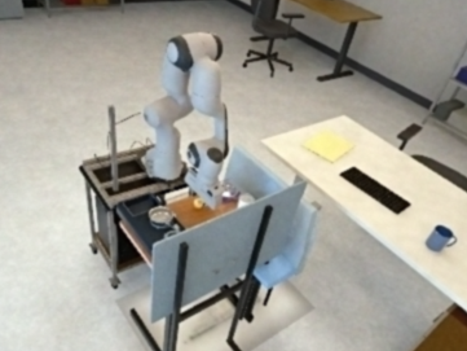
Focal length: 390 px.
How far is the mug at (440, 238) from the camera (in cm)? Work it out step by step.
Physical span ≈ 12.2 cm
Opposite edges: (430, 249), (450, 229)
Apparent span = sqrt((450 - 430)^2 + (249 - 229)^2) = 28 px
Depth = focal length * physical span / apparent span = 390 * 12.2 / 28 = 169.9 cm
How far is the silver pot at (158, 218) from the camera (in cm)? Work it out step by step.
Physical span ≈ 10.0 cm
Opposite edges: (148, 216), (173, 216)
Apparent span = 173 - 148 = 25 px
Depth = focal length * physical span / apparent span = 390 * 10.0 / 25 = 156.0 cm
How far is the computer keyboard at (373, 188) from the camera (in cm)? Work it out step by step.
Physical span ≈ 35.0 cm
Opposite edges: (346, 170), (404, 209)
Apparent span = sqrt((404 - 346)^2 + (209 - 170)^2) = 70 px
Depth = focal length * physical span / apparent span = 390 * 35.0 / 70 = 195.0 cm
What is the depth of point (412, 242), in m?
1.77
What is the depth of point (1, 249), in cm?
229.6
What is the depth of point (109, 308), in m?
2.12
